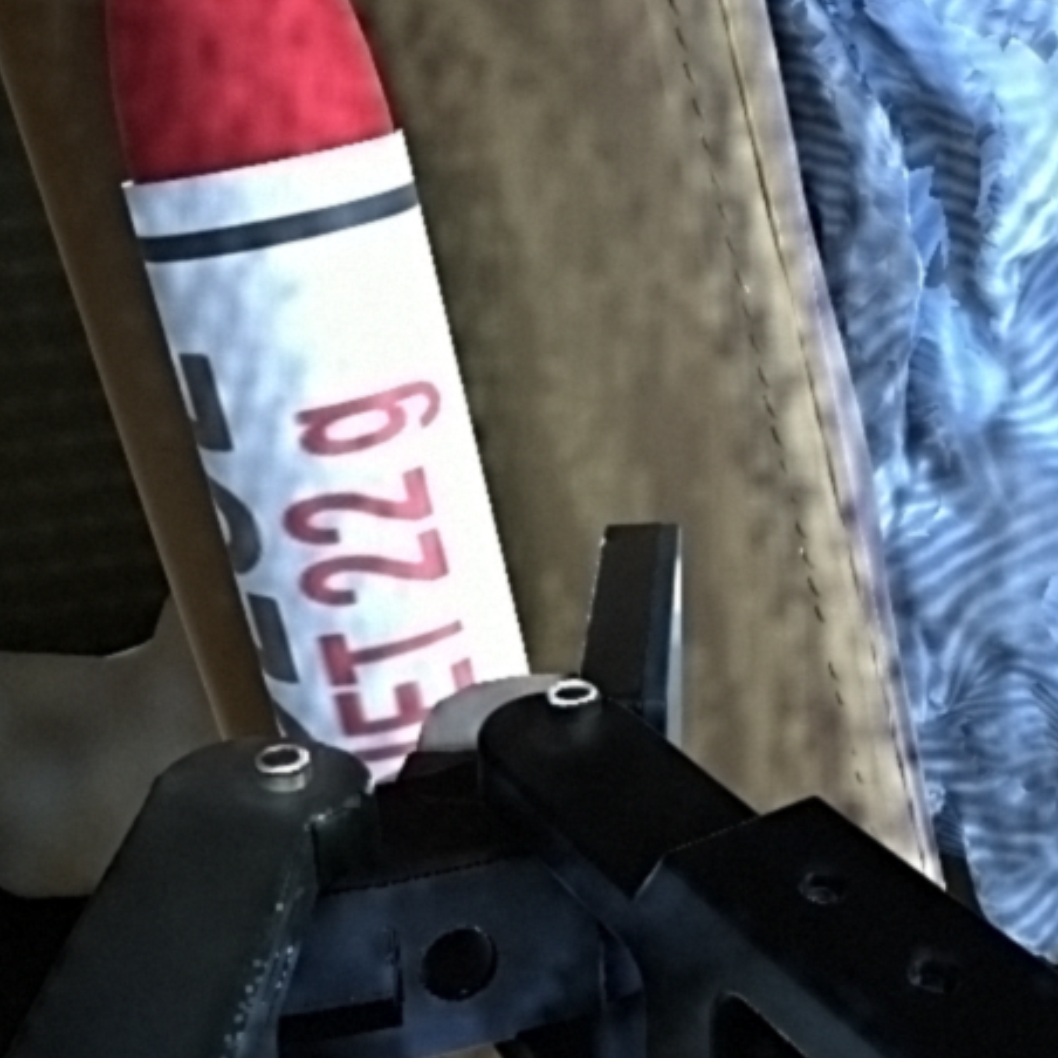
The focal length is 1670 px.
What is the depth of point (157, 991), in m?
0.090
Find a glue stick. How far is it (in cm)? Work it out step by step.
Location: (359, 445)
Endpoints: (180, 384), (444, 308)
Apparent span = √((444 - 180)² + (384 - 308)²) = 275 px
Actual span ≈ 3.4 cm
Distance from the camera = focal length · actual span / apparent span = 1670 · 3.4 / 275 = 20.6 cm
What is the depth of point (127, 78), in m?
0.197
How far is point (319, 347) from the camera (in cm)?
20.1
